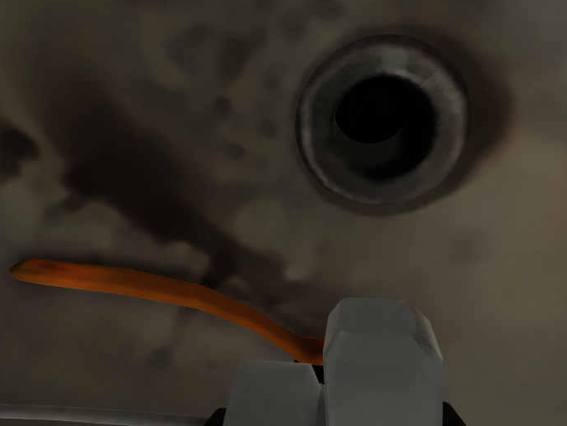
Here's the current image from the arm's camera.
Q: In a straight line, how far is the orange cleaning brush at (281, 337) from the fingertips, in centimetres?
A: 6.6 cm
